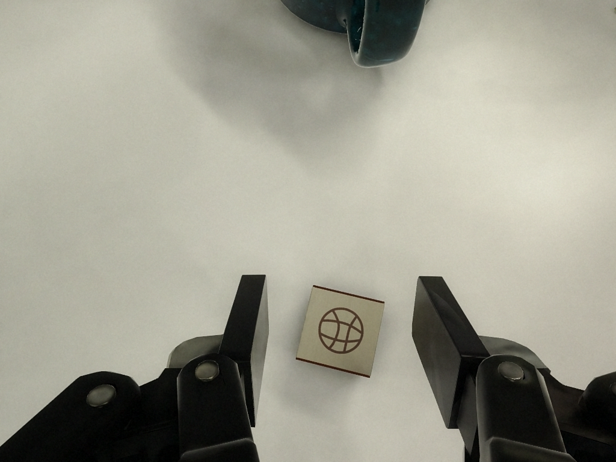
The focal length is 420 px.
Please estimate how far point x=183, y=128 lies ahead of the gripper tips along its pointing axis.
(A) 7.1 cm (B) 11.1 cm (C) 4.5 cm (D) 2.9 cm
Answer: (B) 11.1 cm
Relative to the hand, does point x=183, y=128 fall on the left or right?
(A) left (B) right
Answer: (A) left
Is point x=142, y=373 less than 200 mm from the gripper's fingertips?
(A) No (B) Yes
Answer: (B) Yes
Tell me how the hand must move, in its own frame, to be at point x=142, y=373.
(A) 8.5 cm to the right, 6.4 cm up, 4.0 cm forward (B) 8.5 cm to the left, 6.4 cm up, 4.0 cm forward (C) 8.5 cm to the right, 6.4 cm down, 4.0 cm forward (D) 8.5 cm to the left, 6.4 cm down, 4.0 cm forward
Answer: (D) 8.5 cm to the left, 6.4 cm down, 4.0 cm forward
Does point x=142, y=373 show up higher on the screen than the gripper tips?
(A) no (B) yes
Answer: (A) no
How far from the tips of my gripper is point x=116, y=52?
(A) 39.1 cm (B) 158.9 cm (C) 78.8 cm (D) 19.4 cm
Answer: (D) 19.4 cm
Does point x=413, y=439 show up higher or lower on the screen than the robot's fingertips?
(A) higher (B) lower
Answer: (B) lower
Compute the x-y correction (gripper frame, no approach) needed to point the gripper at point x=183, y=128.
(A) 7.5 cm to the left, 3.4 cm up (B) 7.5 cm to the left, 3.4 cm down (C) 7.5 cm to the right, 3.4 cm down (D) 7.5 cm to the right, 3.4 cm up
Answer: (A) 7.5 cm to the left, 3.4 cm up
